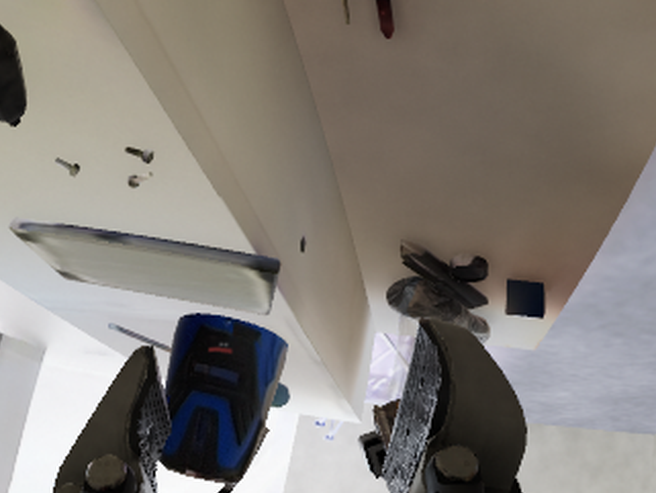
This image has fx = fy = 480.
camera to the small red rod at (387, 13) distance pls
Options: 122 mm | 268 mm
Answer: 268 mm
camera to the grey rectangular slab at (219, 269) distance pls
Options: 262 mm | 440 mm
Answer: 262 mm
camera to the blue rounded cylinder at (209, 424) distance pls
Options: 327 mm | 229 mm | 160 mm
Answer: 327 mm
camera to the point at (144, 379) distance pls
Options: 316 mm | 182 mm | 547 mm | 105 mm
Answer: 105 mm
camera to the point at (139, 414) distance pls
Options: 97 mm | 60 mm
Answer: 97 mm
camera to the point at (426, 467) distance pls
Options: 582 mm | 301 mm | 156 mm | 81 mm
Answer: 81 mm
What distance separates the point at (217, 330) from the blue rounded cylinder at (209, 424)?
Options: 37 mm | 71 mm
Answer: 71 mm
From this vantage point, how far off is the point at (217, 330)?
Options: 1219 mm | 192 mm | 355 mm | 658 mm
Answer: 355 mm
